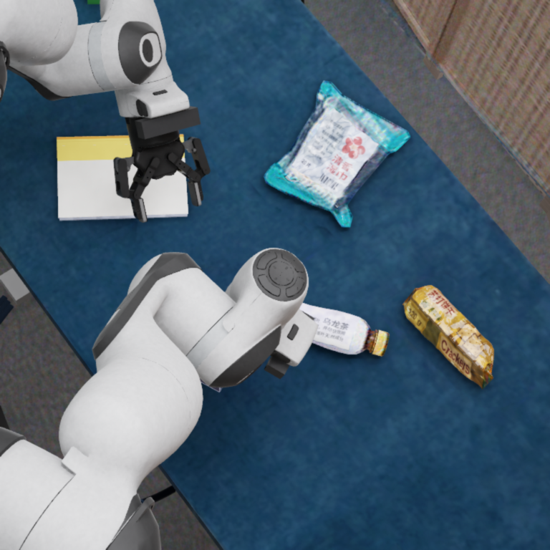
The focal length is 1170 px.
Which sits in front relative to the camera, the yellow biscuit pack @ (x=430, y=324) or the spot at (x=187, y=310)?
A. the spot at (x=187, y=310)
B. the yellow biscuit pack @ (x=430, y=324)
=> A
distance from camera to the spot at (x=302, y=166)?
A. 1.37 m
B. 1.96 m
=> B
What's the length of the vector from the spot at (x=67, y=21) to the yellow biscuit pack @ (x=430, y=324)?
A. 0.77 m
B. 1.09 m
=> A
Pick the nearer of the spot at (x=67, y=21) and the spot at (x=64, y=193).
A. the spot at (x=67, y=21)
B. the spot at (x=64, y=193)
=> A
